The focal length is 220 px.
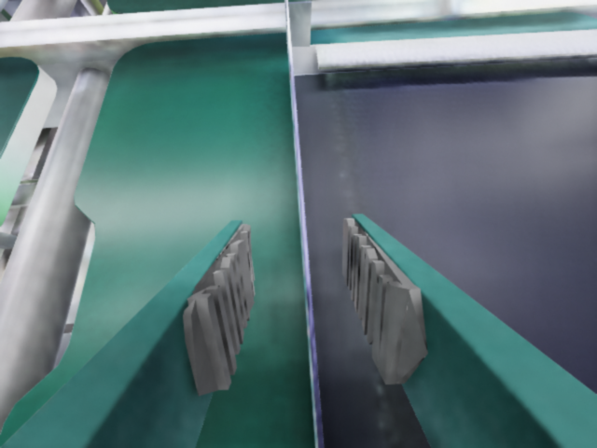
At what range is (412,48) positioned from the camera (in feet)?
0.500

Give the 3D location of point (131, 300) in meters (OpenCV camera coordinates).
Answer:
(-0.101, 0.046, 0.131)

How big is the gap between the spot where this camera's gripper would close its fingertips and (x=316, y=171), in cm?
7.3

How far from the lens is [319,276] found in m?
0.116

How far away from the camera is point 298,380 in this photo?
116mm

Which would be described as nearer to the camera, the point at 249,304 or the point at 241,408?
the point at 249,304

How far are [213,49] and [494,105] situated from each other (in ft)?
0.815

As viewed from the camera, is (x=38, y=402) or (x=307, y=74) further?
(x=307, y=74)

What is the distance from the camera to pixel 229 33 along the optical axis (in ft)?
0.722

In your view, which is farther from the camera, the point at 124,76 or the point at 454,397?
the point at 124,76

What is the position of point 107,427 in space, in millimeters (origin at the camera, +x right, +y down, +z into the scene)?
(-18, 20, 21)

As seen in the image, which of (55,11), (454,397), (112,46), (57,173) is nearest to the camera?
(454,397)

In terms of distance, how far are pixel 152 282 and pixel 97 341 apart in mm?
40

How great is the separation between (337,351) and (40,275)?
21.8cm

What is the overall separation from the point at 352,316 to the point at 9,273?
0.239 meters

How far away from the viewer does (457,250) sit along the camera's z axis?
0.393 feet

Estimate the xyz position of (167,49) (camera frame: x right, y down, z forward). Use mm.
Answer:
(-129, -172, 214)

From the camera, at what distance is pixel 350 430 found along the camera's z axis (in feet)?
0.304

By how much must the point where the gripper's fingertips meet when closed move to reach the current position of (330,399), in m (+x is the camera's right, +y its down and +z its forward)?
(0.014, 0.069, 0.015)

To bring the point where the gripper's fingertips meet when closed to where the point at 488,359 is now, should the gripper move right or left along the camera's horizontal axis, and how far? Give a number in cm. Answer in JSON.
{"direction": "right", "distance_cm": 2.1}

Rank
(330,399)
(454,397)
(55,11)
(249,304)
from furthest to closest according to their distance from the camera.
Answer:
(55,11)
(330,399)
(249,304)
(454,397)

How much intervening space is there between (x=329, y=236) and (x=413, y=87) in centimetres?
13.8

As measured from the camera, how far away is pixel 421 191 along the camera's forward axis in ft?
0.437

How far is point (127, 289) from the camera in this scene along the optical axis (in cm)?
13.3

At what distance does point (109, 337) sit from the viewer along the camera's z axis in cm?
12.4

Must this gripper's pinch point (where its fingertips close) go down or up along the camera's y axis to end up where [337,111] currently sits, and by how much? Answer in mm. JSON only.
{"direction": "up", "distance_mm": 91}

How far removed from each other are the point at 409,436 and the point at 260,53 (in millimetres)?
293
